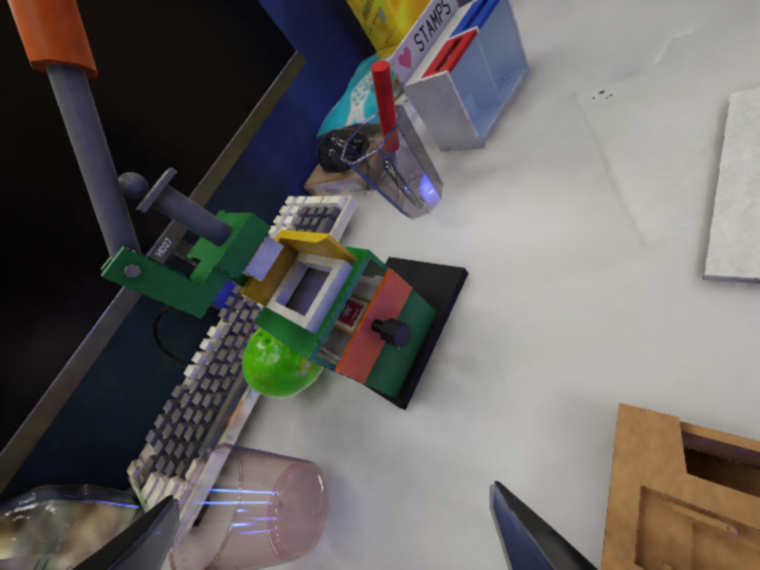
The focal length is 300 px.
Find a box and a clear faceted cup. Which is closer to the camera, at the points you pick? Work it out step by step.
Box: at (481, 81), depth ≈ 33.0 cm
Clear faceted cup: at (391, 154), depth ≈ 29.5 cm
Comparison: 29.5 < 33.0
Closer: clear faceted cup
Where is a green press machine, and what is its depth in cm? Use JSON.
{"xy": [291, 291], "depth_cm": 23.9}
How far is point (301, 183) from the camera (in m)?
0.565
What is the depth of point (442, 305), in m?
0.271
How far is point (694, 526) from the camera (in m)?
0.111
